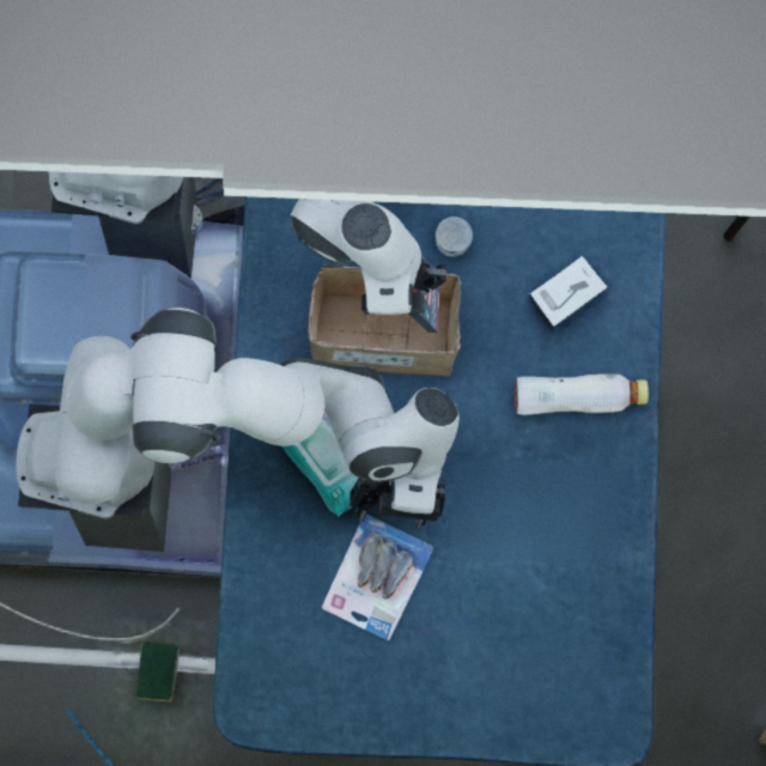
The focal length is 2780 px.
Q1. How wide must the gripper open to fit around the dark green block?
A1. 0.07 m

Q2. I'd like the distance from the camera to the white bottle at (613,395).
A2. 4.53 m

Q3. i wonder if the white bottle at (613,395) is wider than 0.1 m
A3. no

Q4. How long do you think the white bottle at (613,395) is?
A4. 0.20 m

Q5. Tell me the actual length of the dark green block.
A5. 0.11 m

